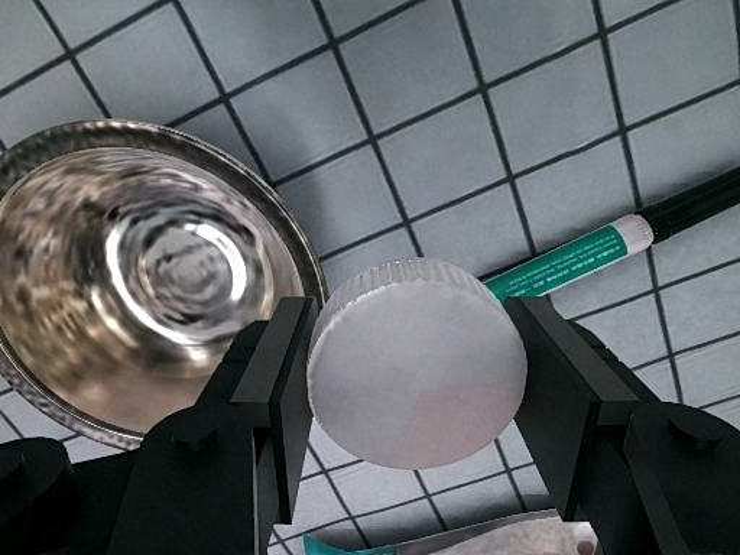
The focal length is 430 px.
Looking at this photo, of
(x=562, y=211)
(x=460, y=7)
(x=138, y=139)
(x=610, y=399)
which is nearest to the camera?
(x=610, y=399)

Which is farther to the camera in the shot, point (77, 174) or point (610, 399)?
point (77, 174)

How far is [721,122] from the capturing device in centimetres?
17.6

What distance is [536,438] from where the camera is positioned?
74mm

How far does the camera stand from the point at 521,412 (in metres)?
0.08

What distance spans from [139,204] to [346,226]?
0.09 meters

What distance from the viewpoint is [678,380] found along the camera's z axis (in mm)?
220

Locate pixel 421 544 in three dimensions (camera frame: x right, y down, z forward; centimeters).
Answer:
(2.9, 14.9, 24.1)

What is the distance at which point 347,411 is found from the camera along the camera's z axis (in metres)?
0.08

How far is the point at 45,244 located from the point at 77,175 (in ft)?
0.12

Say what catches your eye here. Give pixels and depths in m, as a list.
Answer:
- black marker cap [720, 191]: 0.172 m
- green marker [639, 233]: 0.177 m

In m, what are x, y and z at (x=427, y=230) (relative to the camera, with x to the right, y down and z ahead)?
(0.026, -0.021, 0.193)

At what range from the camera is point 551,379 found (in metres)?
0.07

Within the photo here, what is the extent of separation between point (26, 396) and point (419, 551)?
204mm

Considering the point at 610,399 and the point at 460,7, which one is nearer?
the point at 610,399

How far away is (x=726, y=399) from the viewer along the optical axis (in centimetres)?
22.4

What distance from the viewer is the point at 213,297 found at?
7.94 inches

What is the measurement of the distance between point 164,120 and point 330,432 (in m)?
0.15
